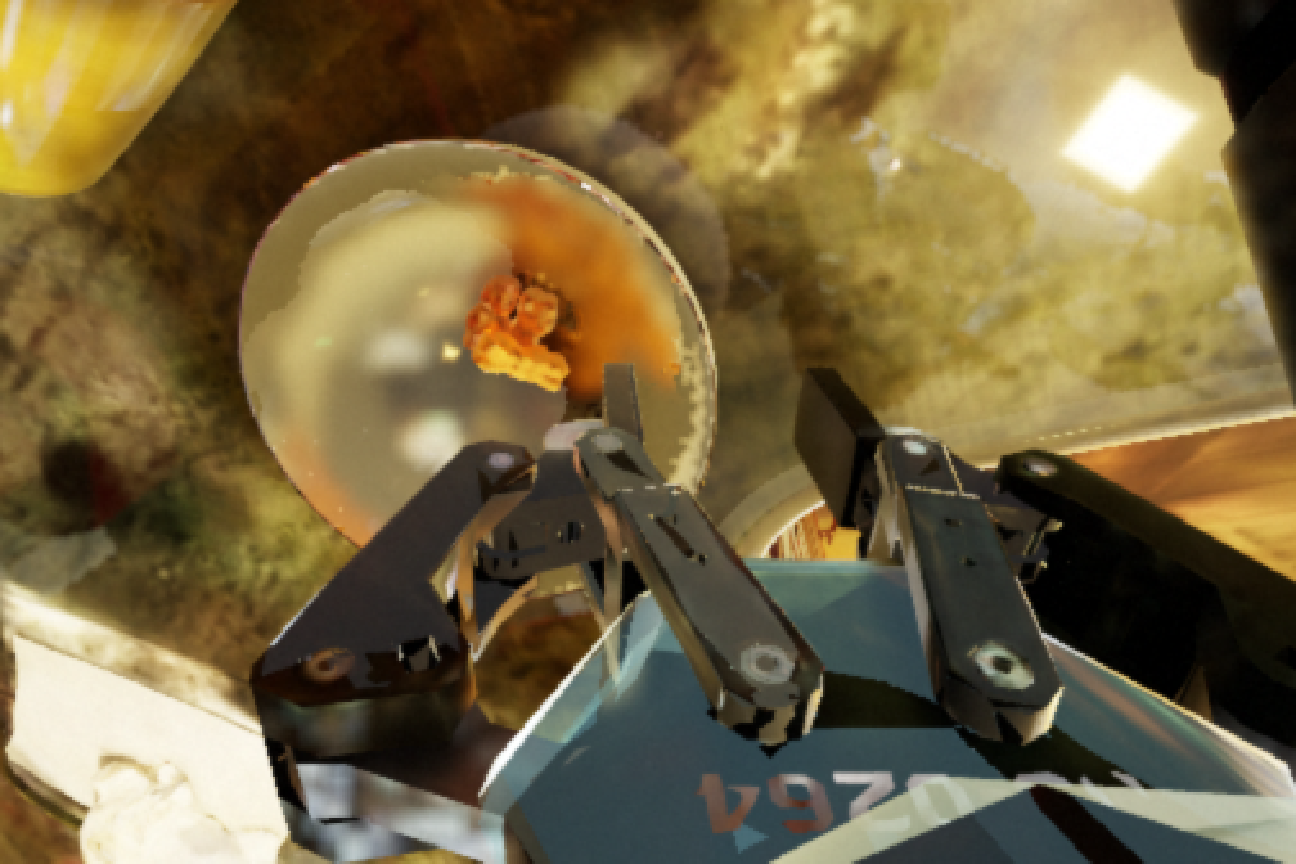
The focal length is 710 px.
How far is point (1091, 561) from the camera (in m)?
0.118
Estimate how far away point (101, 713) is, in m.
0.363
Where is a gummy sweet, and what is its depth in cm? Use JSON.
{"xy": [492, 309], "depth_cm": 21.3}
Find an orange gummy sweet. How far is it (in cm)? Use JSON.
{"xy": [541, 371], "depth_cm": 21.4}
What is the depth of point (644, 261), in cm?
18.7
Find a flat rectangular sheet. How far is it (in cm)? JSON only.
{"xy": [217, 759], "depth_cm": 36.1}
